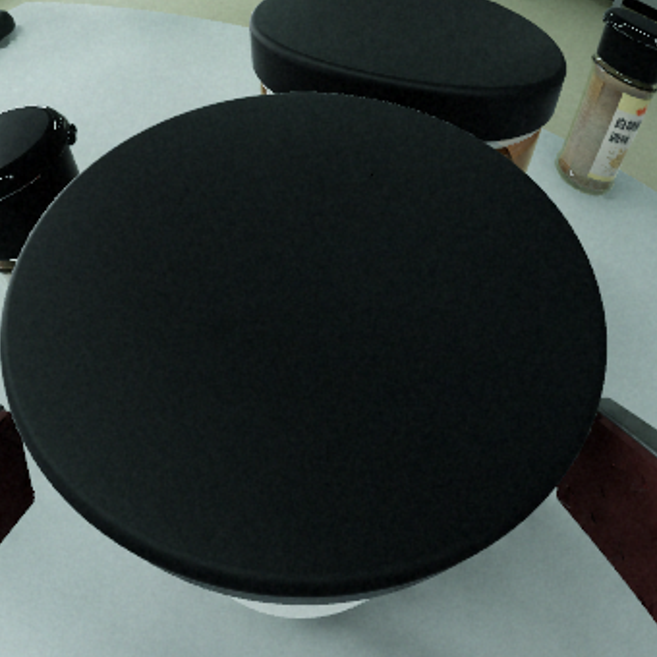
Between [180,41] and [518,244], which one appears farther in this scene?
[180,41]

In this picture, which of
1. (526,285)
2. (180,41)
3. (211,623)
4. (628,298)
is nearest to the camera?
(526,285)

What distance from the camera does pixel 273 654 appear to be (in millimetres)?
134

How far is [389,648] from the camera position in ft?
0.45

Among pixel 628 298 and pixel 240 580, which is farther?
pixel 628 298

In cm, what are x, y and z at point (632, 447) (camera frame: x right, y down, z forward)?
(4.0, 1.4, 5.6)

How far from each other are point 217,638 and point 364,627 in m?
0.05

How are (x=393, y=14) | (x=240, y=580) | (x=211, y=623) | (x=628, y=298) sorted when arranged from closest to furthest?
(x=240, y=580) → (x=393, y=14) → (x=211, y=623) → (x=628, y=298)

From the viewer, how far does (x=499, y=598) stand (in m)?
0.15

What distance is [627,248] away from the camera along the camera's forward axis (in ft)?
0.81

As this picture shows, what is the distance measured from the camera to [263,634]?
0.14 metres

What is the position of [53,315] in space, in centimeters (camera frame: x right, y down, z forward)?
(-3.5, -0.2, 5.7)

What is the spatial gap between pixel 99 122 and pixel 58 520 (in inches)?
10.25

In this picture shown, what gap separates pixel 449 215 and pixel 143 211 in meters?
0.04

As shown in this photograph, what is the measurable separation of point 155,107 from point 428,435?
1.071ft

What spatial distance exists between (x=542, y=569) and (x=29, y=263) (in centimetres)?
17.6

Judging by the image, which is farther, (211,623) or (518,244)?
(211,623)

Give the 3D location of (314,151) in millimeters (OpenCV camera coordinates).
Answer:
(-2, -28, 77)

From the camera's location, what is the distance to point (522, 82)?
0.323ft

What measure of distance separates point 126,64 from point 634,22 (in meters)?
0.36

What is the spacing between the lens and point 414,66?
98 millimetres

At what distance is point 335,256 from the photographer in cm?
6.4

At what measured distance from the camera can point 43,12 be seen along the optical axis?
0.47 meters
